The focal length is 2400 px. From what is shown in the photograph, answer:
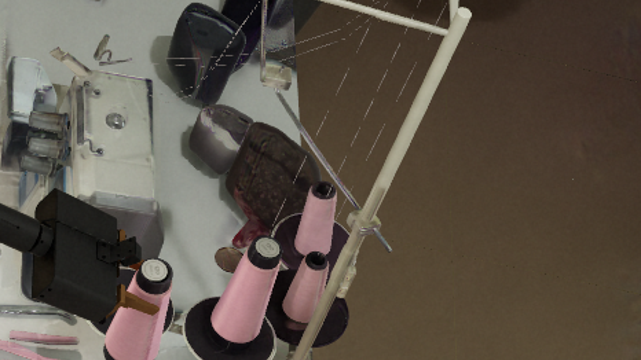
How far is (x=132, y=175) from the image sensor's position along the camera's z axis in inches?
122.64

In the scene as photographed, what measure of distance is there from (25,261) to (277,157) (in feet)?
1.272

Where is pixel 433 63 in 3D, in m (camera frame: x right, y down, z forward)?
(0.128, -0.131, 2.718)

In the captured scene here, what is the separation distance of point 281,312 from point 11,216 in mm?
528

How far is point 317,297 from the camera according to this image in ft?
10.217

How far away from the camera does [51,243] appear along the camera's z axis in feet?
9.068

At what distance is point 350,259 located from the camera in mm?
2940

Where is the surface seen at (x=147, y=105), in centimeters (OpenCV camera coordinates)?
(-23.1, -10.0, 320.8)

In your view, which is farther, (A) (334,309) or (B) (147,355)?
(A) (334,309)

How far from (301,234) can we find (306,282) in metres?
0.131

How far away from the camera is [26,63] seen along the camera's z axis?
336.9 cm

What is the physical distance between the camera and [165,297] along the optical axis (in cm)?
284.0

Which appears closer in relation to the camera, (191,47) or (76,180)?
(76,180)

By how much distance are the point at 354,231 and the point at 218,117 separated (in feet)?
1.822

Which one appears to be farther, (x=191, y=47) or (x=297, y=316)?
(x=191, y=47)

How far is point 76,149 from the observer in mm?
3135

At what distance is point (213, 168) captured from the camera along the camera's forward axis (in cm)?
342.9

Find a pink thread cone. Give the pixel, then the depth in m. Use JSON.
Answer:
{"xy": [127, 335], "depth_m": 2.884}
